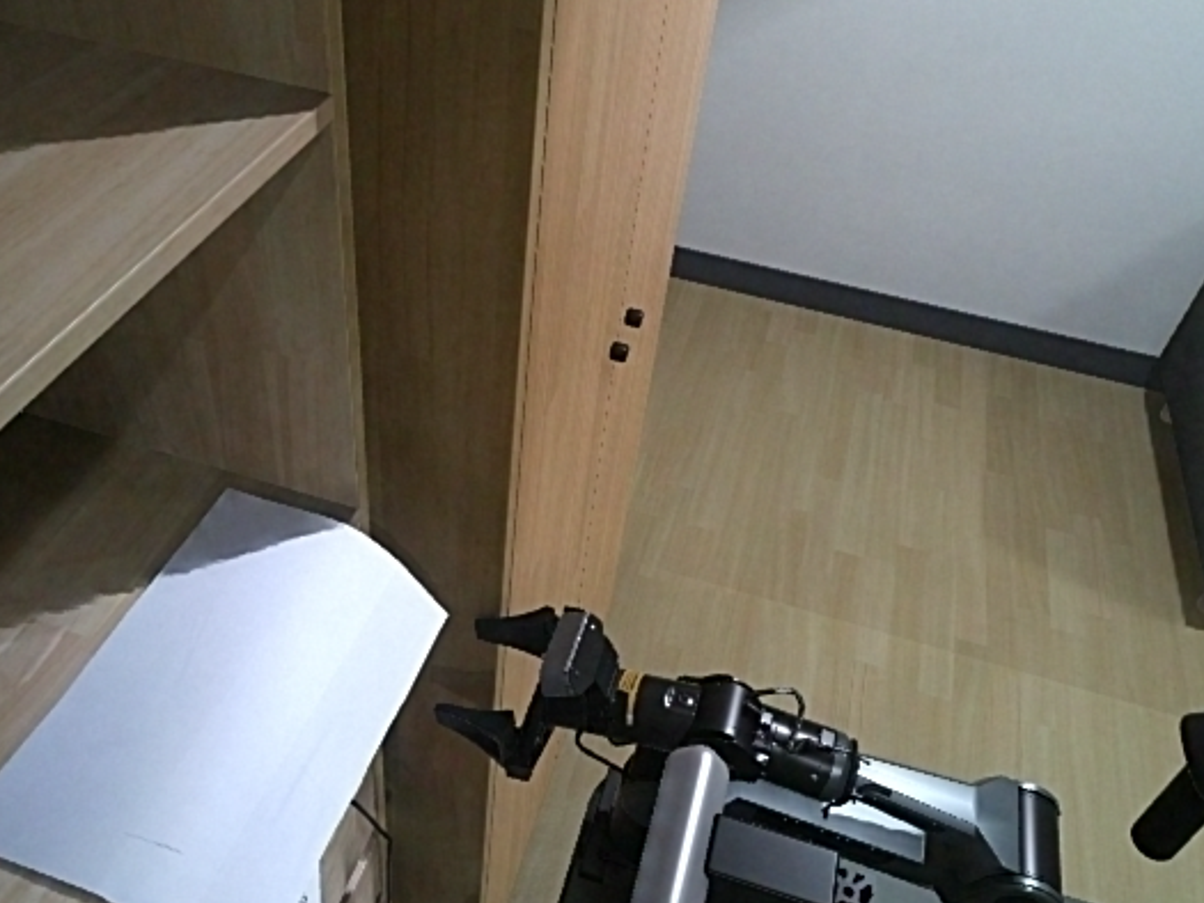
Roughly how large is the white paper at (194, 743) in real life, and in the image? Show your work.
Physical span: about 29.0 cm
Opposite edges: (107, 900), (321, 515)
Span in pixels = sqrt((321 - 107)^2 + (900 - 515)^2) = 440 px
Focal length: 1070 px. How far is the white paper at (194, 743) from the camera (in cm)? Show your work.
Distance = focal length * physical span / span in pixels = 1070 * 29.0 / 440 = 70.5 cm
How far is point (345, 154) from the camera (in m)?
0.636
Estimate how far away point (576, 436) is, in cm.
112.6
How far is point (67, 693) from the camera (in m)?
0.682
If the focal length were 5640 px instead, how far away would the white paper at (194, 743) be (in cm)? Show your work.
Distance = focal length * physical span / span in pixels = 5640 * 29.0 / 440 = 371.7 cm
